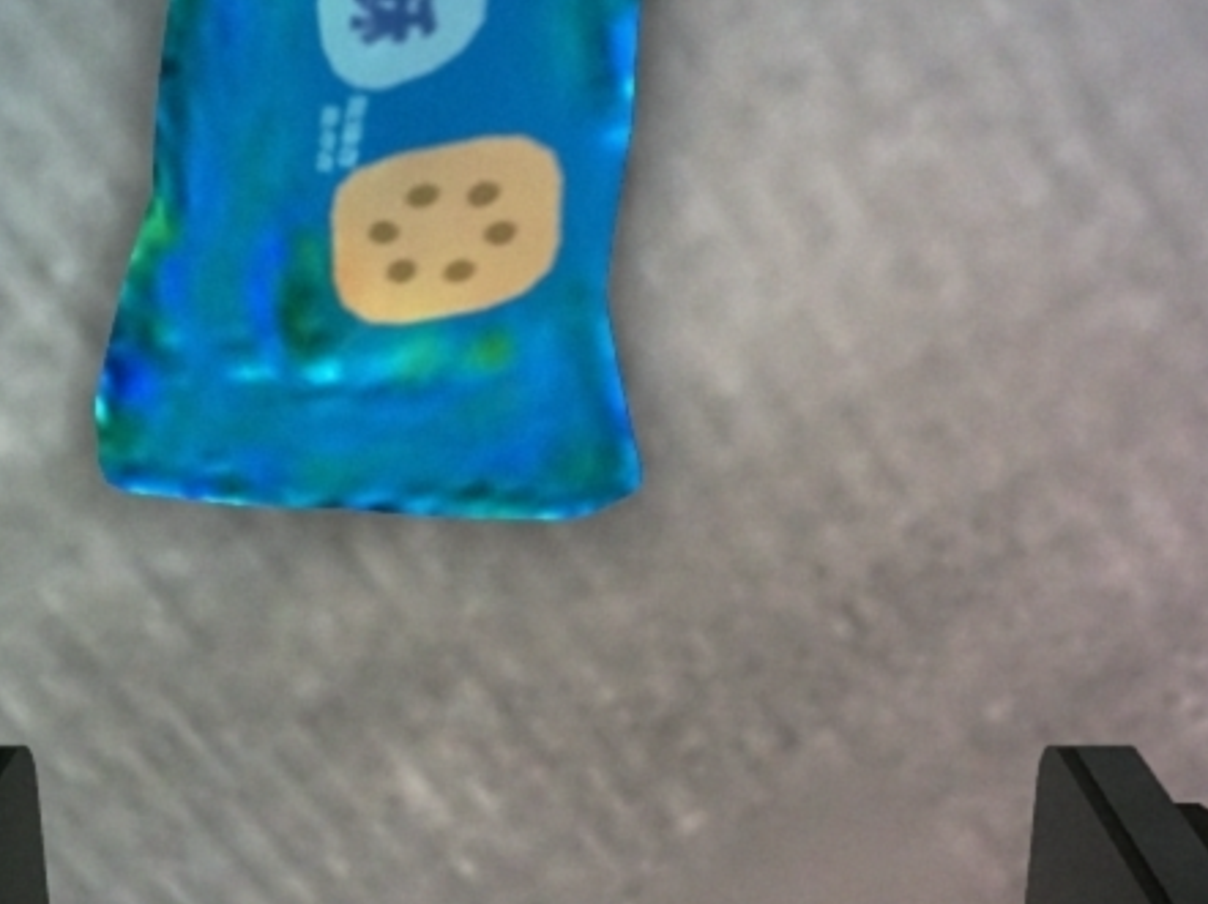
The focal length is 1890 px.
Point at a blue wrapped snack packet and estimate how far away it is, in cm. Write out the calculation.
Position in the image: (438, 219)
Edges: (136, 242), (611, 244)
Apparent size = sqrt((611 - 136)^2 + (244 - 242)^2) = 475 px
Physical size ≈ 6.4 cm
Distance = focal length * physical size / apparent size = 1890 * 6.4 / 475 = 25.5 cm
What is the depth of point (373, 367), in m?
0.248
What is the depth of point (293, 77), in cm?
23.6
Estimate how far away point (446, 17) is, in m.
0.234
